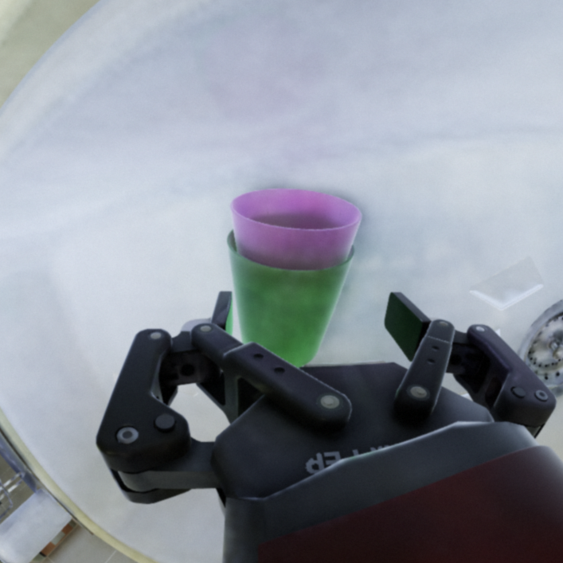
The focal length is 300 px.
In camera coordinates, the spot at (x=203, y=92) has a depth of 9 cm.
Between the sink drain strainer at (x=553, y=339) and the spot at (x=61, y=433), the greater distance from the camera belongs to the spot at (x=61, y=433).
Depth-wise, of the spot at (x=277, y=248) and the white soap pump bottle at (x=36, y=529), the nearer is the spot at (x=277, y=248).
The spot at (x=223, y=250) appears at a camera distance of 24 cm.
In camera coordinates, the spot at (x=439, y=157) has a depth of 17 cm.
Of the spot at (x=162, y=505) and the spot at (x=453, y=229), the camera is closer to the spot at (x=453, y=229).
